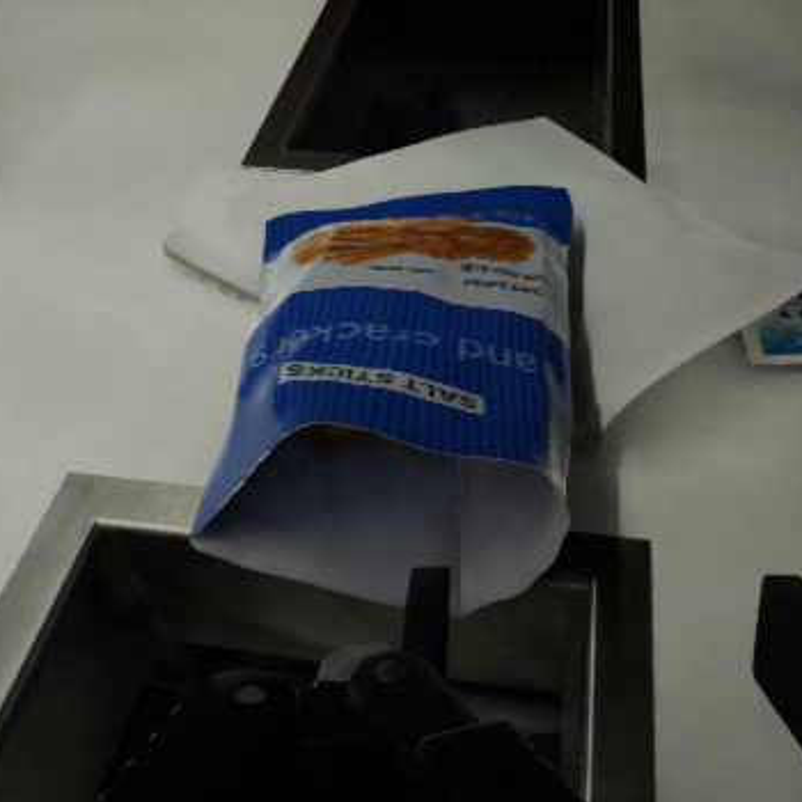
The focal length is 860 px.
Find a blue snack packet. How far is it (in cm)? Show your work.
Location: (482, 500)
Edge pixels: (234, 401), (572, 401)
Span in the image = 572 - 234 = 338 px
Real span ≈ 9.5 cm
Distance = focal length * real span / span in the image = 860 * 9.5 / 338 = 24.2 cm
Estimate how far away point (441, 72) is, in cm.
71.3
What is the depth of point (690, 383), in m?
0.310
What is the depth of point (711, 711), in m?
0.229
